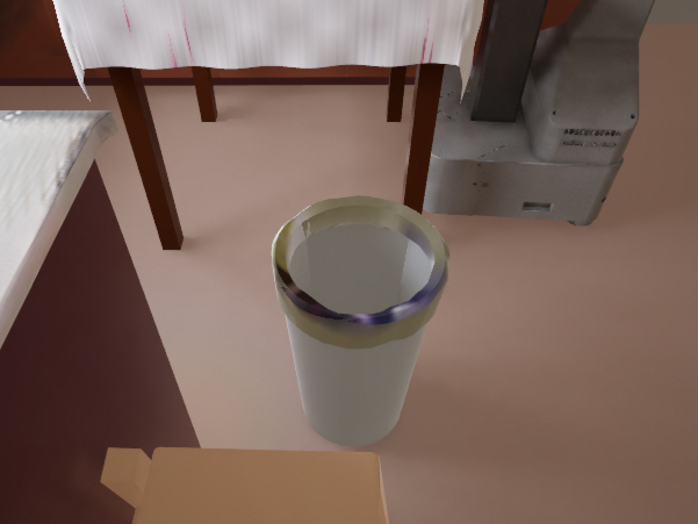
the bin seen at (364, 291) depth estimate: 119.4 centimetres
point (152, 510) range from camera: 53.2 centimetres
estimated depth of point (373, 466): 57.0 centimetres
range delta point (318, 221) minus point (359, 327): 17.2 centimetres
camera-to-point (481, 215) distance: 164.6 centimetres
